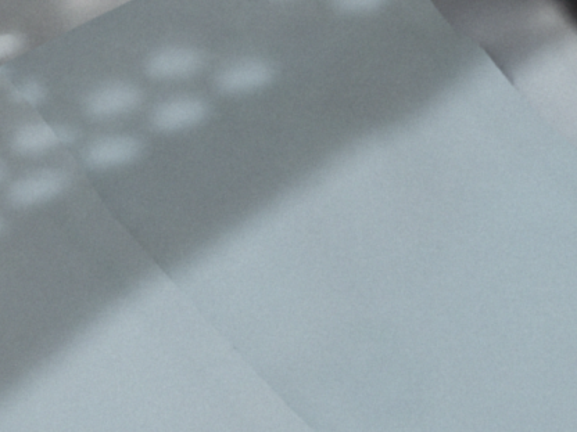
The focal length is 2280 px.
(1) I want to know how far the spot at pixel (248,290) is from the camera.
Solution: From where the picture was taken, the spot at pixel (248,290) is about 32.3 centimetres away.
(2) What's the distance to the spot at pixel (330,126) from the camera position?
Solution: The distance from the camera to the spot at pixel (330,126) is 33.9 centimetres.
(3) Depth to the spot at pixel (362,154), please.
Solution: The depth at the spot at pixel (362,154) is 33.6 centimetres.
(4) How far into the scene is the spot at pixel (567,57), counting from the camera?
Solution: The camera sees the spot at pixel (567,57) at a depth of 35.1 centimetres.
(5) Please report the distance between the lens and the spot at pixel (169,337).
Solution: Along the camera's viewing axis, the spot at pixel (169,337) is 31.8 centimetres out.
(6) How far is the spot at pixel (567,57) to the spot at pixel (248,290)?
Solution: distance from the spot at pixel (567,57) to the spot at pixel (248,290) is roughly 6.6 centimetres
